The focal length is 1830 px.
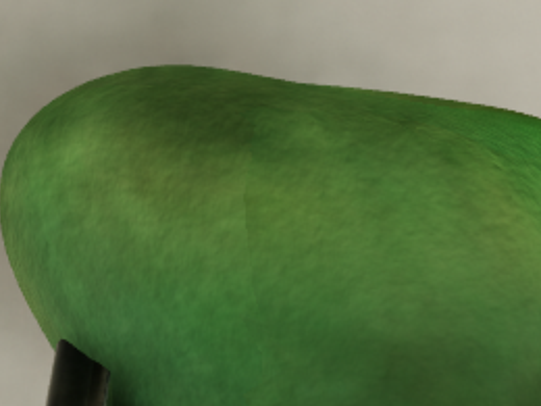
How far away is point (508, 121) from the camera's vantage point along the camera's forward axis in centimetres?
19.2

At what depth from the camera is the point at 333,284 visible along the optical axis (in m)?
0.170

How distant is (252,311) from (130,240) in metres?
0.015

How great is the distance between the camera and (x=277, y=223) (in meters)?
0.172

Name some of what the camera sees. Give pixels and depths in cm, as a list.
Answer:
- green toy fruit (392, 400): 17.0 cm

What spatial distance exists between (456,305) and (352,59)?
104 mm

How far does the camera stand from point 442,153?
0.176 m

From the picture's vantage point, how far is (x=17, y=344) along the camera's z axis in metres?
0.270

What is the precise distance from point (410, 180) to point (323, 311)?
0.049ft

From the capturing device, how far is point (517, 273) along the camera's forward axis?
0.174 meters

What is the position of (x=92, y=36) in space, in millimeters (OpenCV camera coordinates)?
(-26, -24, 267)

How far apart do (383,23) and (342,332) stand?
0.108 meters

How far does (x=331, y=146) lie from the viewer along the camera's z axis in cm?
17.5

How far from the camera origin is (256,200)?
173 millimetres

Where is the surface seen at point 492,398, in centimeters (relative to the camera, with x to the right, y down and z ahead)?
(2.1, 1.8, 17.2)
